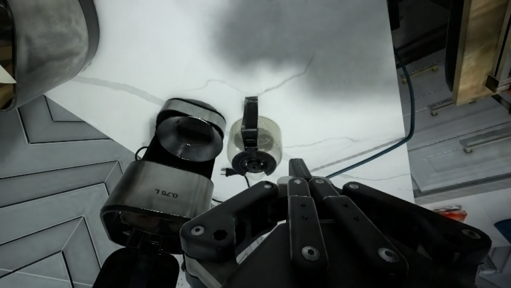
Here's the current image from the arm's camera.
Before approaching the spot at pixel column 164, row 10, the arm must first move 18cm left and 17cm up.
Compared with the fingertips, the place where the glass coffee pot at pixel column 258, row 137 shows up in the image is higher.
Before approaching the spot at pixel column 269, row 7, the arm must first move 1cm left and 17cm up.
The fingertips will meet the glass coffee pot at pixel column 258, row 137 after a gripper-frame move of 3cm left, 4cm down and 23cm forward.
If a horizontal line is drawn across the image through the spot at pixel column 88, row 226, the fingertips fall above it.
